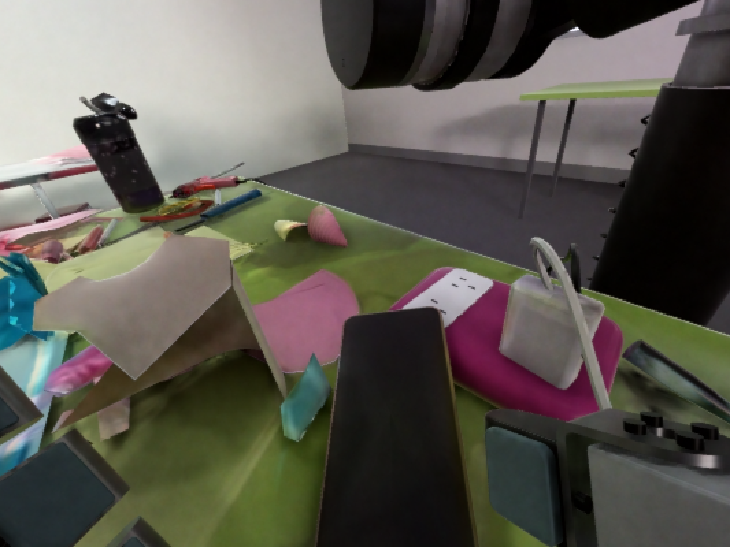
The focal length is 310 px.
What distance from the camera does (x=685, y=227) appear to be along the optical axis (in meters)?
0.377

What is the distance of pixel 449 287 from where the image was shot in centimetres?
25.3

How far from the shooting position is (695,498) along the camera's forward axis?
50 mm

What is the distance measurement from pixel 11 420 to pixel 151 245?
46.1cm

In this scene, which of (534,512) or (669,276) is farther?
(669,276)

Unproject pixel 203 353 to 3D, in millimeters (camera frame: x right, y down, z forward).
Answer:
(-120, 59, 228)

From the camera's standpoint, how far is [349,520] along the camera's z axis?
5.55 inches

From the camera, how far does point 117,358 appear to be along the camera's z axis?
11.9 cm

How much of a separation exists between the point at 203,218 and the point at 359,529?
1.759ft

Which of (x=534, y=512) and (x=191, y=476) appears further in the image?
(x=191, y=476)

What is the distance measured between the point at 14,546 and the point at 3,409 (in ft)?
0.101

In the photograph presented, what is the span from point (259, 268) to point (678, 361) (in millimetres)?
395

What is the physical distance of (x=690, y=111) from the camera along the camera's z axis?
1.112ft

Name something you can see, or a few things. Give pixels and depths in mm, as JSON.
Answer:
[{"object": "pink paper scrap", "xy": [78, 216], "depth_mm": 612}, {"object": "dark water bottle", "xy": [108, 140], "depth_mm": 545}, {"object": "smartphone", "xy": [408, 502], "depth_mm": 140}, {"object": "blue offcuts", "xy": [22, 309], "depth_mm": 308}, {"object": "beige curved paper", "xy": [154, 322], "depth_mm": 135}, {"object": "white cable", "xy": [581, 327], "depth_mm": 116}]

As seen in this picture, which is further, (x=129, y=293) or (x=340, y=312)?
(x=340, y=312)

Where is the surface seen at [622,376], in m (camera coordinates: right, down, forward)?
(0.174, 0.070, 0.206)

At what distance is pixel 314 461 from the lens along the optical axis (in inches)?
7.13

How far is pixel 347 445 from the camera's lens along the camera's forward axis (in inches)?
6.49
